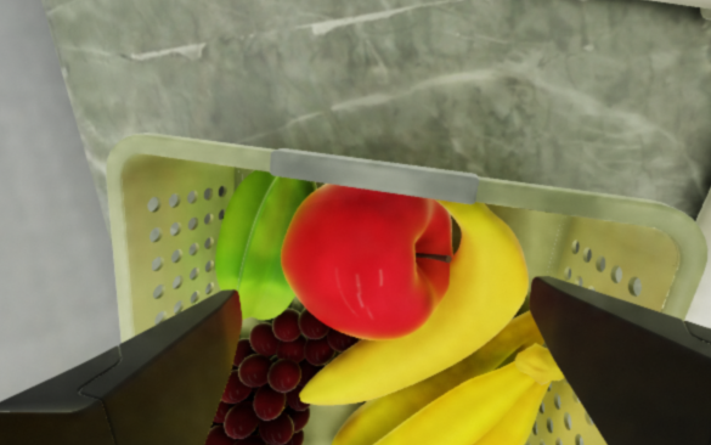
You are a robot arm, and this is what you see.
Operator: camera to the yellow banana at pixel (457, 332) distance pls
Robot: Approx. 18.5 centimeters.
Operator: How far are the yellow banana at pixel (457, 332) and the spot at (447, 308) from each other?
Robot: Approx. 1.2 centimeters.
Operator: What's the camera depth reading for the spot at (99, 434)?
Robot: Approx. 5.4 centimeters.
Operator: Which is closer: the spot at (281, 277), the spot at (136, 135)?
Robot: The spot at (136, 135).
